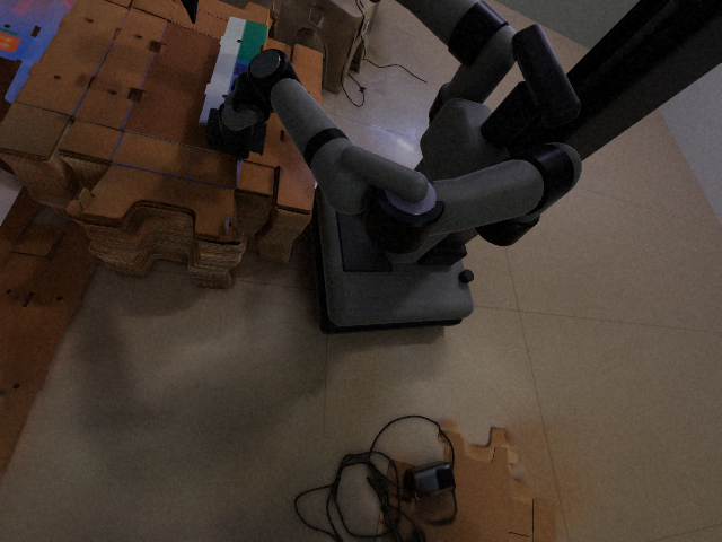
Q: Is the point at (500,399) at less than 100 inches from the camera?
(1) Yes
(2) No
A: 1
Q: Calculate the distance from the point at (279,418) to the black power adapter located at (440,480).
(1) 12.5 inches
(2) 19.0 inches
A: 2
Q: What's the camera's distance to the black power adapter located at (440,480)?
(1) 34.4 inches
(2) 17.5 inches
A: 1
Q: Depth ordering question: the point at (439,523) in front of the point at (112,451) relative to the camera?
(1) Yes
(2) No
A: 2
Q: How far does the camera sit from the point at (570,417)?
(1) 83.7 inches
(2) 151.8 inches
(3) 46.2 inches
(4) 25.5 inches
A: 3
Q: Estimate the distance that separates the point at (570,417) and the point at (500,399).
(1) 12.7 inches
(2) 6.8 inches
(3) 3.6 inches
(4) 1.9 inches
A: 1
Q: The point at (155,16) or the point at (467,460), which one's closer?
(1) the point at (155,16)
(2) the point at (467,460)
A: 1
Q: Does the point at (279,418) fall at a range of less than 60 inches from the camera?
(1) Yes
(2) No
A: 1
